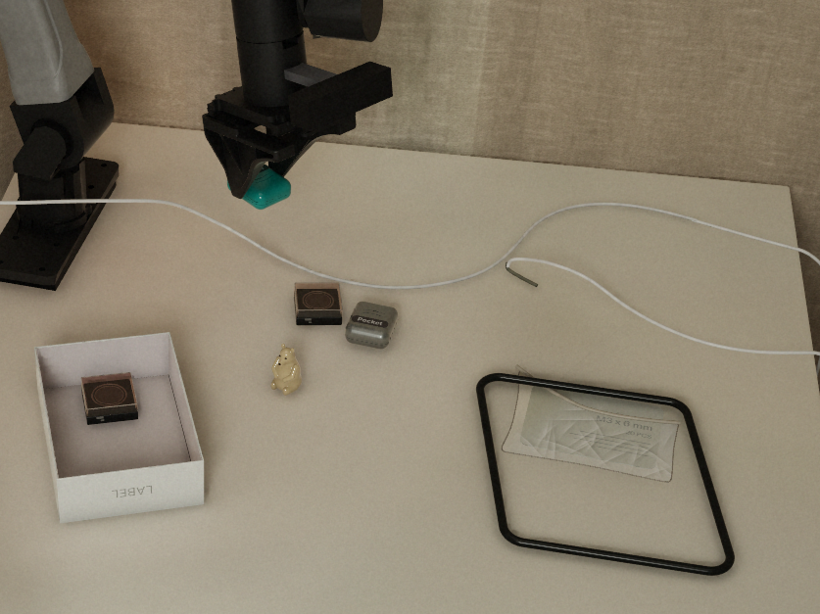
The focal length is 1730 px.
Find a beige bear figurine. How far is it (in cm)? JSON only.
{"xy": [288, 363], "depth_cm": 147.0}
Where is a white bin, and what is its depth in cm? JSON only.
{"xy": [84, 461], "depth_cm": 140.3}
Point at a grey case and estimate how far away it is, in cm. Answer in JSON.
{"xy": [382, 323], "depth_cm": 153.6}
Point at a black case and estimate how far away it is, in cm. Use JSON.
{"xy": [121, 400], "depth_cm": 143.7}
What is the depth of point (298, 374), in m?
1.479
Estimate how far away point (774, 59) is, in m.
1.714
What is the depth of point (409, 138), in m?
1.805
